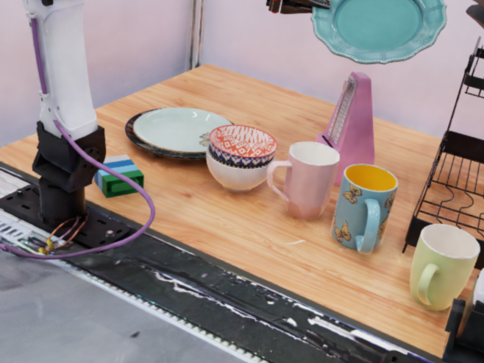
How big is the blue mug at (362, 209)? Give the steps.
Real size ≈ 13.9 cm
Opposite edges: (353, 250), (374, 165)
Apparent size = √((374 - 353)² + (250 - 165)²) = 88 px
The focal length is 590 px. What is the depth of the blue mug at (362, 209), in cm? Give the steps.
Distance from the camera = focal length × real size / apparent size = 590 × 13.9 / 88 = 93.2 cm
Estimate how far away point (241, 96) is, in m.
1.415
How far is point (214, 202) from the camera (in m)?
0.999
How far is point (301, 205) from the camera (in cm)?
96.5
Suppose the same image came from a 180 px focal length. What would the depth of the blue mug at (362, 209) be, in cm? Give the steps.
Distance from the camera = focal length × real size / apparent size = 180 × 13.9 / 88 = 28.4 cm
